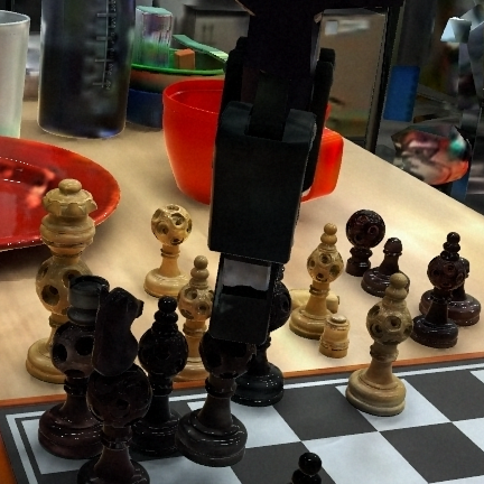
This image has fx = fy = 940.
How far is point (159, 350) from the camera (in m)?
0.39
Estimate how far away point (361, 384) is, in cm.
44.7
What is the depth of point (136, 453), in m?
0.40
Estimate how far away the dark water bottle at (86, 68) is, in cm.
93.0
